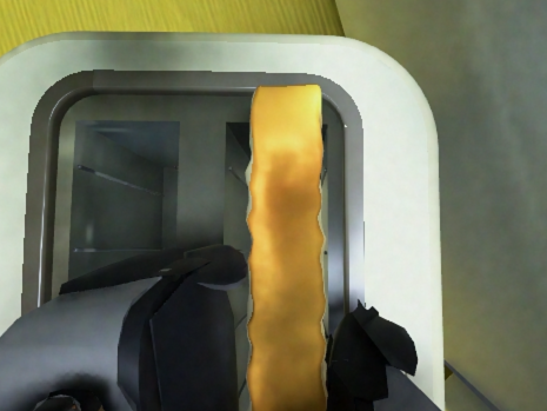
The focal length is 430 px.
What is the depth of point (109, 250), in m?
0.14
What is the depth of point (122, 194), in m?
0.14
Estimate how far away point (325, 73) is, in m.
0.11
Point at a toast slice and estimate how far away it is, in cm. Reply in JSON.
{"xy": [287, 323], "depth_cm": 7.9}
